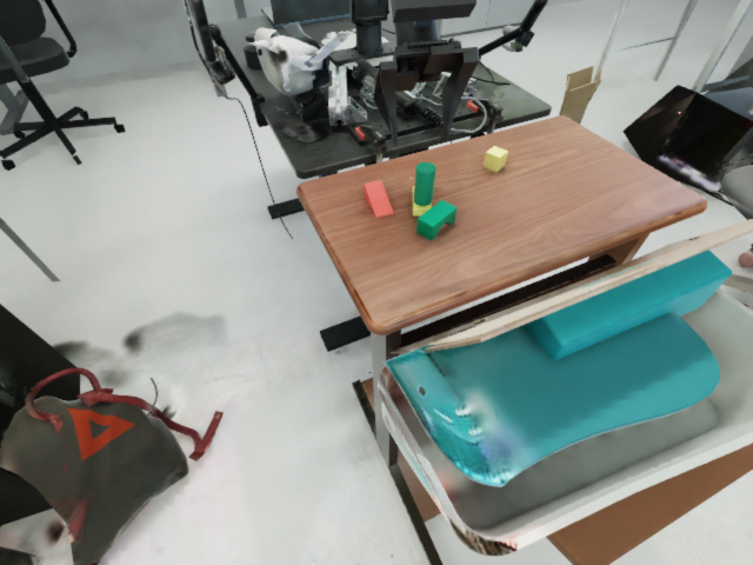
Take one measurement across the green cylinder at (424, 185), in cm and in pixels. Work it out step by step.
True span: about 6.5 cm
Opposite edges: (423, 205), (426, 162)
Apparent span = sqrt((426 - 423)^2 + (205 - 162)^2) = 43 px
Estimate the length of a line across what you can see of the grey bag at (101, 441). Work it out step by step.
True span: about 37.9 cm
Opposite edges: (41, 380), (156, 496)
Apparent span = sqrt((156 - 41)^2 + (496 - 380)^2) = 163 px
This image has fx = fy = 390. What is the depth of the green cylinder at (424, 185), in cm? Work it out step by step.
Depth = focal length * true span / apparent span = 390 * 6.5 / 43 = 59.0 cm
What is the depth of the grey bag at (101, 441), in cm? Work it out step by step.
Depth = focal length * true span / apparent span = 390 * 37.9 / 163 = 90.7 cm
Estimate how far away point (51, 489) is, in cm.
81.9
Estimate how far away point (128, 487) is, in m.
0.91
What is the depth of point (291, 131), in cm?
82.2
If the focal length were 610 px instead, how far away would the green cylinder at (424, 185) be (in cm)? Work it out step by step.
Depth = focal length * true span / apparent span = 610 * 6.5 / 43 = 92.2 cm
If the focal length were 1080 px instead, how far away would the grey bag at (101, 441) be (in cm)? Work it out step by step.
Depth = focal length * true span / apparent span = 1080 * 37.9 / 163 = 251.1 cm
